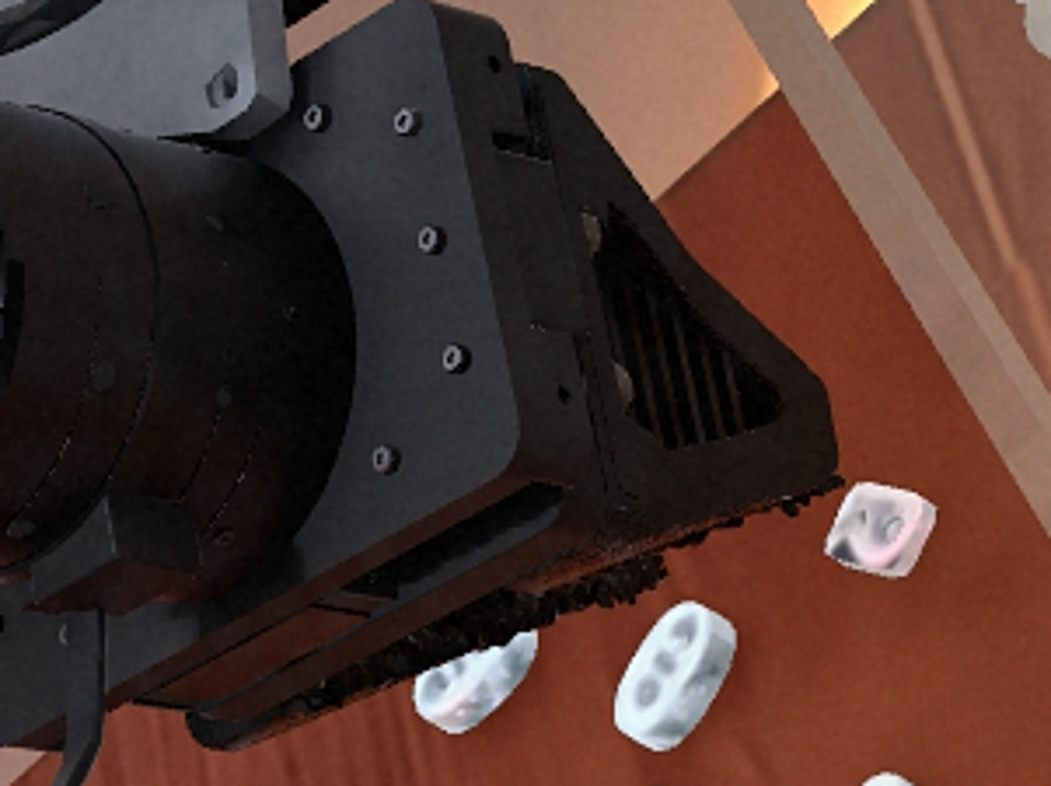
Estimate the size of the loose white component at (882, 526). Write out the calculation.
True size ≈ 1.3 cm
Opposite edges: (865, 569), (897, 489)
Size in the image = sqrt((897 - 865)^2 + (569 - 489)^2) = 86 px
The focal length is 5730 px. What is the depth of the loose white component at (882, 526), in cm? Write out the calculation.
Depth = focal length * true size / size in the image = 5730 * 1.3 / 86 = 86.6 cm
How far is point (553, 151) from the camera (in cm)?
73.2
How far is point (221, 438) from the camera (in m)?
0.694
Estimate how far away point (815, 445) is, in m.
0.784
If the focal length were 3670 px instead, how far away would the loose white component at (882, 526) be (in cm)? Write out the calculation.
Depth = focal length * true size / size in the image = 3670 * 1.3 / 86 = 55.5 cm
